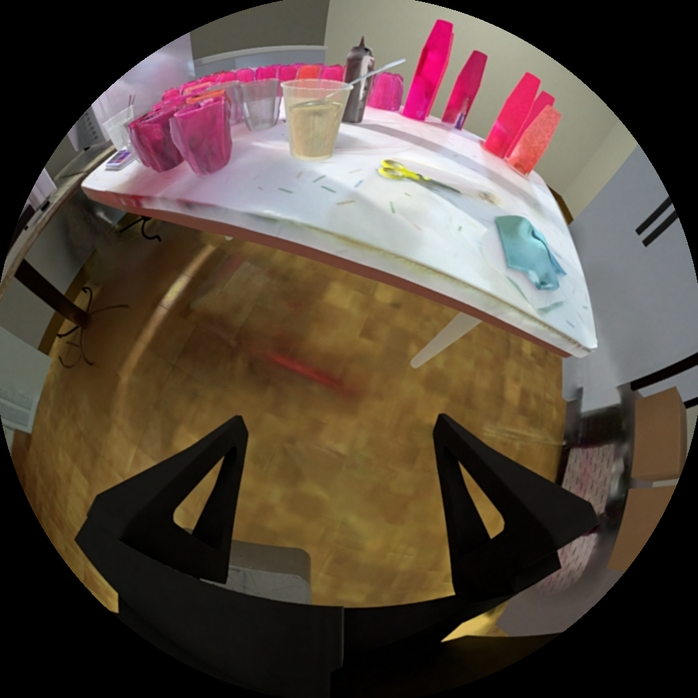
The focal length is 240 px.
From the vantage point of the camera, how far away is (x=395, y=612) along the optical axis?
0.146 feet

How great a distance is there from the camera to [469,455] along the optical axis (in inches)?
2.76

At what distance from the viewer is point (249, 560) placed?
475mm

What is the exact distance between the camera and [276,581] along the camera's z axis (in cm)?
42.4

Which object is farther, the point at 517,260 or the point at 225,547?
the point at 517,260

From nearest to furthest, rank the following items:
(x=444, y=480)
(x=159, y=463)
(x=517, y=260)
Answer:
(x=159, y=463) < (x=444, y=480) < (x=517, y=260)

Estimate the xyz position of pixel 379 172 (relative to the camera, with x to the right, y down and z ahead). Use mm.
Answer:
(45, -260, 293)

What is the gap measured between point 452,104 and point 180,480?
909mm

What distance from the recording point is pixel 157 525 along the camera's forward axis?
0.039 meters

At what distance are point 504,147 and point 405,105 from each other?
30.6cm

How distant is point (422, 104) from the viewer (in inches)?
16.21

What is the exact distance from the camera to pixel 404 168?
30.3cm

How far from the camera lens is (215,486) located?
0.083 metres

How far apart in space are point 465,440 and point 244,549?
0.844 metres

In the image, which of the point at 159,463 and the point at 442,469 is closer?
the point at 159,463

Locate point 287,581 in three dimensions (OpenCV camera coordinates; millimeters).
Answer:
(-163, 623, 429)

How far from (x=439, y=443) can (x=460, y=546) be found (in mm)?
47
